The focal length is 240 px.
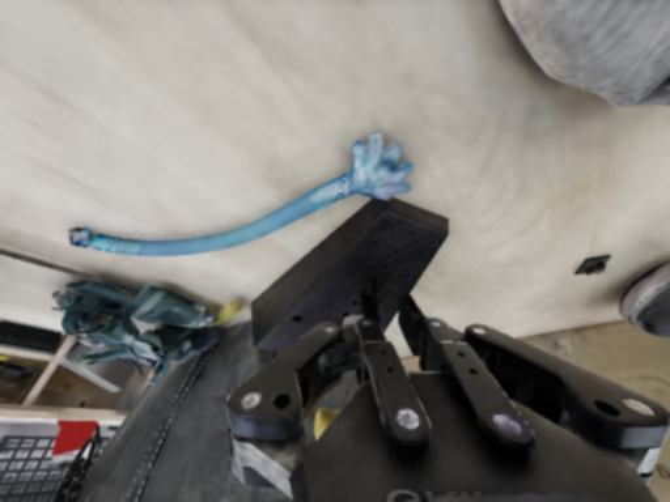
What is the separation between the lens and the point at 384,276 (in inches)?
7.20

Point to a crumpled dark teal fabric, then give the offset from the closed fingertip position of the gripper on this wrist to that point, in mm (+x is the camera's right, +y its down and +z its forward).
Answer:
[106,310], offset (-231, 13, 44)

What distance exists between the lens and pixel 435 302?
0.270 meters

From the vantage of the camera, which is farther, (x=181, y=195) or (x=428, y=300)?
(x=428, y=300)

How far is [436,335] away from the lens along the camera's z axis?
108 mm

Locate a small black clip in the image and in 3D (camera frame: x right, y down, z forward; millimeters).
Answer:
(586, 266), at (215, 13, 206)

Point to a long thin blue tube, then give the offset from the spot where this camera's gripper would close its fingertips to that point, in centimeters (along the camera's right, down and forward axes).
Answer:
(368, 174), offset (-1.6, -7.8, -4.0)

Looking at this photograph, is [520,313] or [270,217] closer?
[270,217]

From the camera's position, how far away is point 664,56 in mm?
75

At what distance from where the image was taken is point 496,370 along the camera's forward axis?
112 millimetres

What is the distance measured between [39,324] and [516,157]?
1.859 ft

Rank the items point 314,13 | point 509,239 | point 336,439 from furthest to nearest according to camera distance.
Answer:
point 509,239
point 314,13
point 336,439

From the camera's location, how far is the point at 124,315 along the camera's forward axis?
22.1 centimetres

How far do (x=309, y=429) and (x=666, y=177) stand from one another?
0.352 m

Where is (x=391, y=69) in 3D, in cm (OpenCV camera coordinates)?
(2.4, -7.5, 10.0)

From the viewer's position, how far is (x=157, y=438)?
0.865 ft

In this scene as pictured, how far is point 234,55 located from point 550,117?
0.144 m

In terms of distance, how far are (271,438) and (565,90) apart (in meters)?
0.176

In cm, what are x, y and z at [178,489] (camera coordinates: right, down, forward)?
(-14.3, 21.9, 22.2)

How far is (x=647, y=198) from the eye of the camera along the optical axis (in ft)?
0.499
